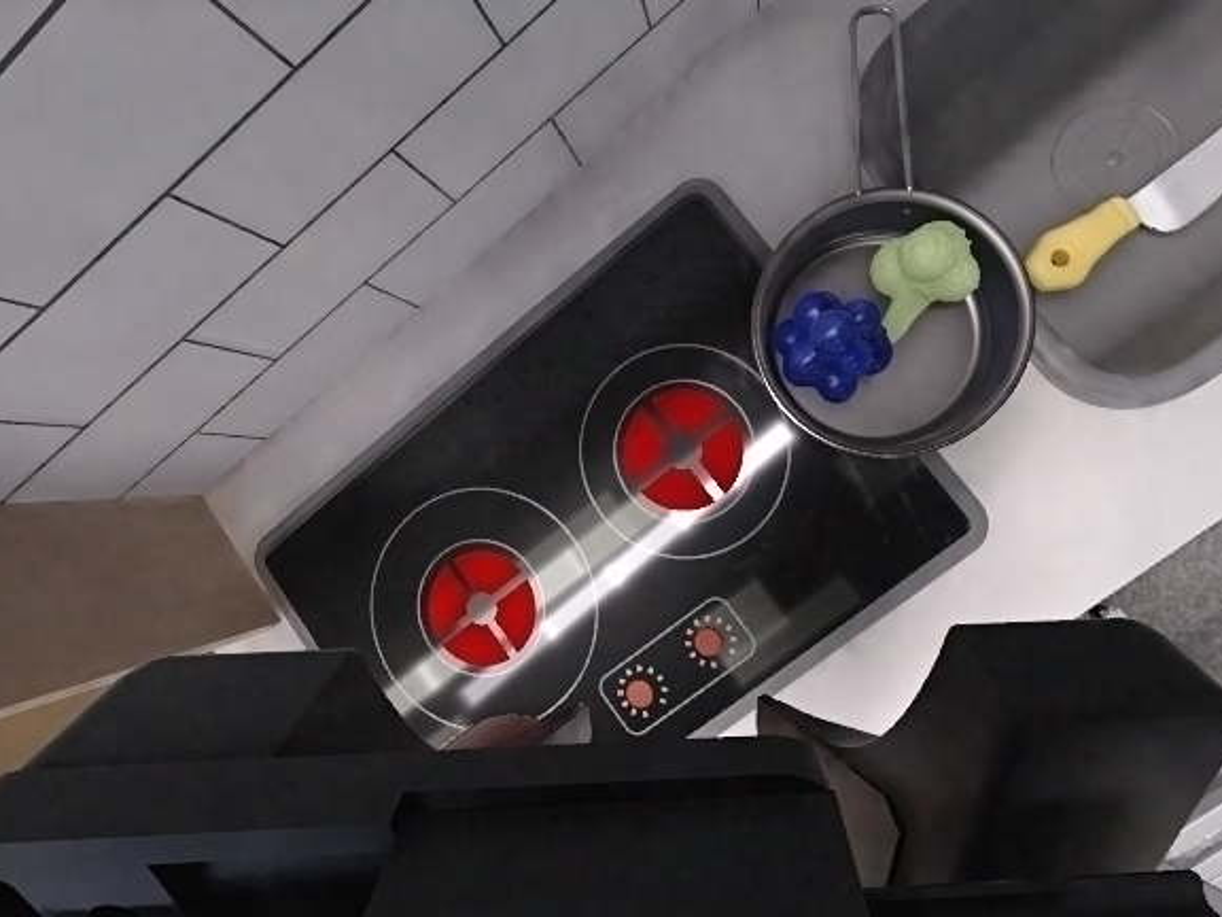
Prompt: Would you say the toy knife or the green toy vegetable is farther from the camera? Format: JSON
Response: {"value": "toy knife"}

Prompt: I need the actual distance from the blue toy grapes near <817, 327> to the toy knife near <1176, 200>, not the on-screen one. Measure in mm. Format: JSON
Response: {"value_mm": 218}

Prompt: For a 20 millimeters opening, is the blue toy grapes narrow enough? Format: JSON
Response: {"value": false}

